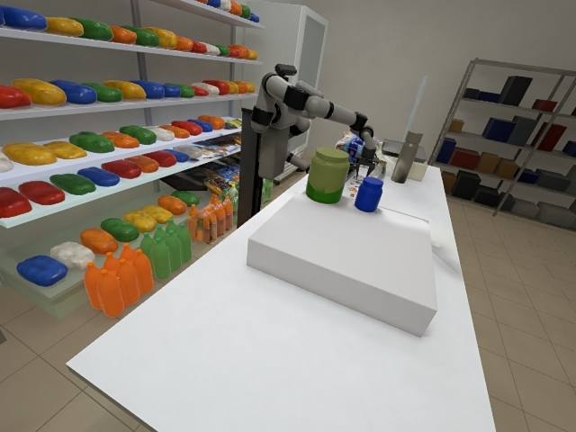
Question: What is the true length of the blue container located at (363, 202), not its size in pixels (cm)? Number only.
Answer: 10.8

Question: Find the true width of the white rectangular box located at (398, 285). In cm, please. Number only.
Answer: 41.3

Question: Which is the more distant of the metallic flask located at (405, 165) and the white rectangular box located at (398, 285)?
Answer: metallic flask

